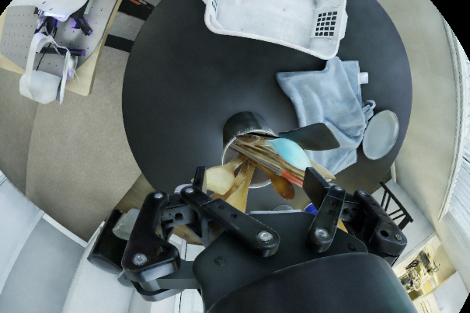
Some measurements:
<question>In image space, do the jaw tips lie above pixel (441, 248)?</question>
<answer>Yes.</answer>
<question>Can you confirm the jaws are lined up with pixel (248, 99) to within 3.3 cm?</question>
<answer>No.</answer>
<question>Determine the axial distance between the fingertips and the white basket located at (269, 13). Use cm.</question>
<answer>31.5 cm.</answer>
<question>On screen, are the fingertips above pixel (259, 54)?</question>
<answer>No.</answer>
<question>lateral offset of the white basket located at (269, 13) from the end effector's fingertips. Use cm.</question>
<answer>8.7 cm to the right.</answer>
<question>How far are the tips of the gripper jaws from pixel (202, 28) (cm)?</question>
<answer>40.1 cm.</answer>
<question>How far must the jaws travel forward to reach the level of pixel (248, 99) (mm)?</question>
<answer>355 mm.</answer>
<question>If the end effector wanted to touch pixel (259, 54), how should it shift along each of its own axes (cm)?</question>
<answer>6.5 cm to the right, then 16.2 cm up, then 33.5 cm forward.</answer>
